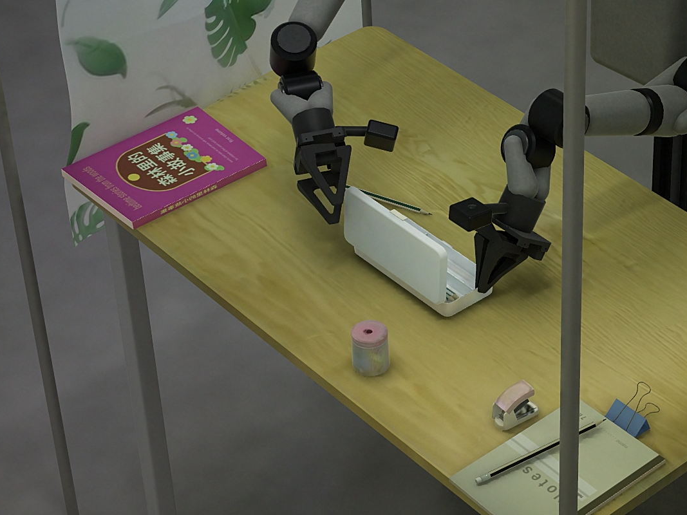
### Tell me which of the magenta book near column 158, row 187 and the black pencil near column 536, row 451 sits nearer to the lens.
A: the black pencil
B: the magenta book
A

### distance from camera to the blue binder clip near column 617, row 412?
A: 12.9 ft
B: 8.6 ft
B

### Is pixel column 277, row 505 or is the pink mini stapler near column 519, row 405 the farther one from the camera?
A: pixel column 277, row 505
B: the pink mini stapler near column 519, row 405
A

### please estimate depth for the white pencil case near column 375, row 231
A: 3.1 ft
B: 9.3 ft
C: 4.5 ft
D: 6.5 ft
B

### How much distance separates the camera from pixel column 46, row 484?
A: 18.0 ft
B: 12.1 ft
B

### What's the camera's distance to pixel column 633, row 360?
A: 6.4 ft
B: 3.2 ft
C: 9.0 ft
D: 4.5 ft
C

### Which is closer to the camera if you compare pixel column 628, row 495 and pixel column 38, row 320?
A: pixel column 628, row 495
B: pixel column 38, row 320
A

### What's the camera's distance to pixel column 544, row 137?
A: 6.0 ft
B: 9.1 ft
B

